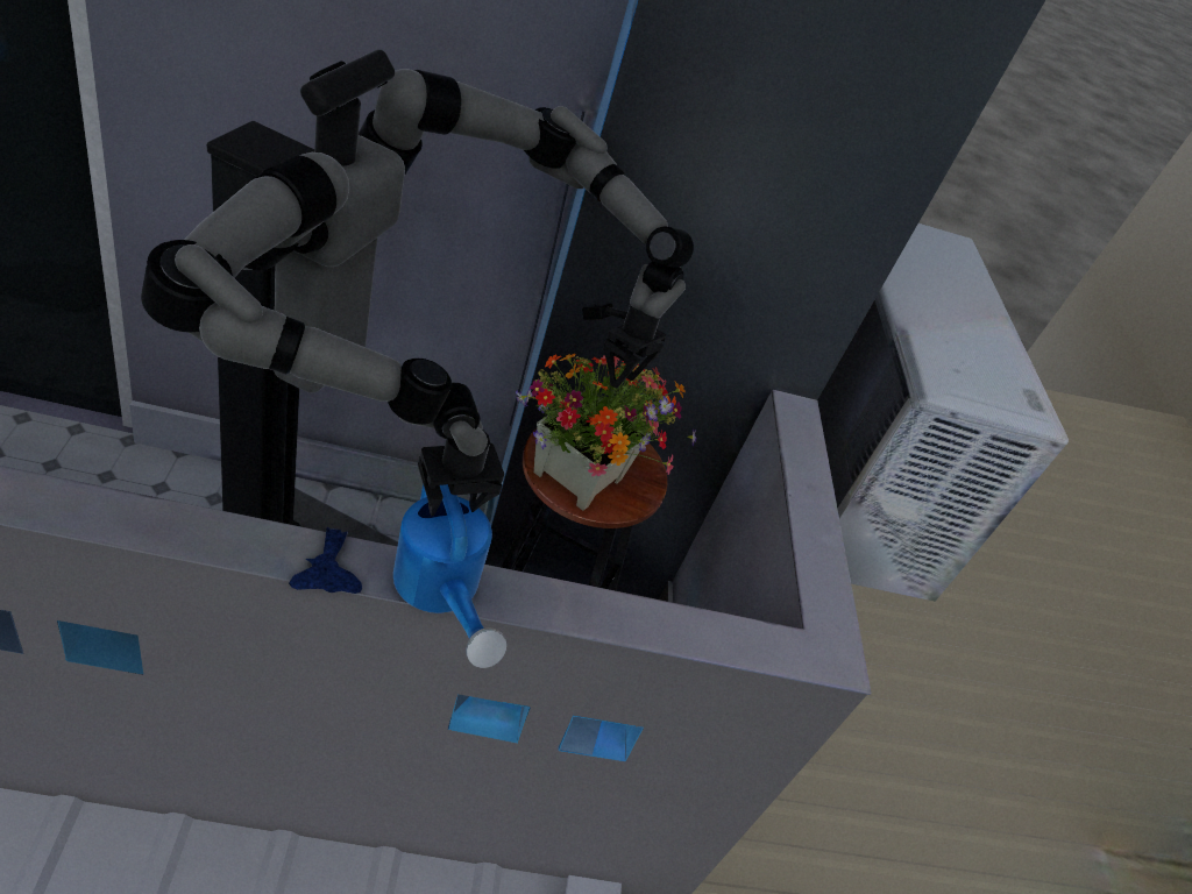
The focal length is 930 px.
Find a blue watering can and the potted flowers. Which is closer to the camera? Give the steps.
Blue watering can: at (447, 561), depth ~ 130.1 cm
Potted flowers: at (602, 435), depth ~ 162.4 cm
Compare the depths: 130.1 < 162.4
Closer to the camera: blue watering can
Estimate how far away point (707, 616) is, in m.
1.518
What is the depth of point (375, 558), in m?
1.431
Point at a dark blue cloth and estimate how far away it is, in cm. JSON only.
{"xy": [325, 574], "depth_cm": 137.9}
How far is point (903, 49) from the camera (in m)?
1.503
